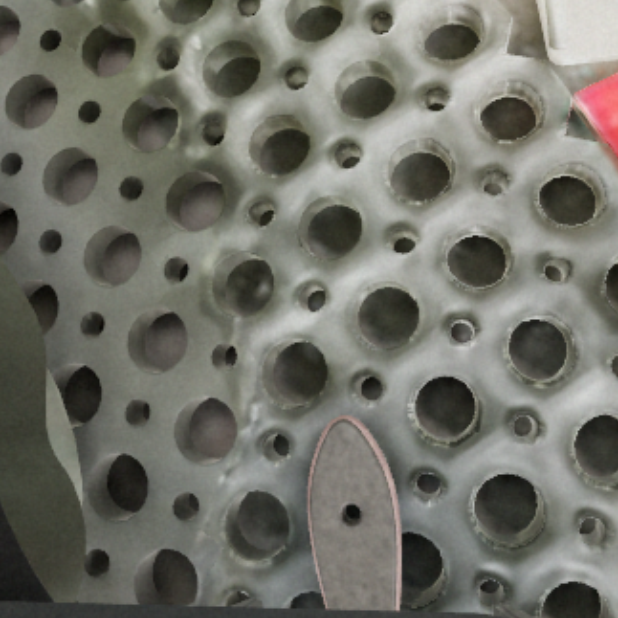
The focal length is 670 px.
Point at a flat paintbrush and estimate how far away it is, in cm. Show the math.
Location: (358, 546)
Opposite edges: (308, 512), (399, 512)
Span in the image = 399 − 308 = 91 px
Physical span ≈ 3.0 cm
Distance from the camera = focal length × physical span / span in the image = 670 × 3.0 / 91 = 22.1 cm
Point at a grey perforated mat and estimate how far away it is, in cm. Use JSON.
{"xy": [83, 110], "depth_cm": 27.1}
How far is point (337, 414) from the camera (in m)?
0.23
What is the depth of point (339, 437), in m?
0.22
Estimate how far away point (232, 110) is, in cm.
25.6
